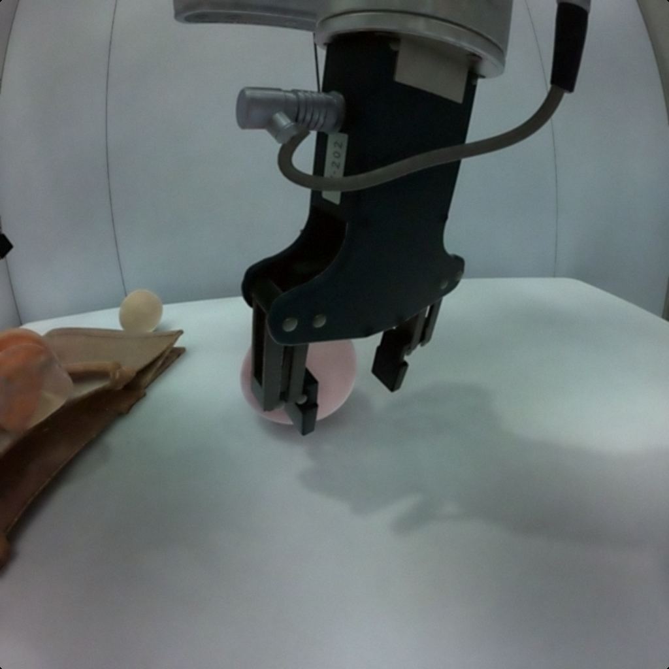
Tell me if the spot at (257, 231) is farther away than the spot at (307, 112). Answer yes or no. Yes.
Of the two, the spot at (102, 551) and the spot at (151, 285), which is closest to the camera? The spot at (102, 551).
The spot at (423, 161) vs the spot at (121, 436), which is nearer the lens? The spot at (423, 161).
How far away from the viewer does the spot at (72, 151) sit? 0.416 m.
Measure the straight-line distance from the spot at (307, 112) to the spot at (102, 551). 0.177 m.
Distance between the spot at (72, 151) and the spot at (423, 161) please 0.711 m.
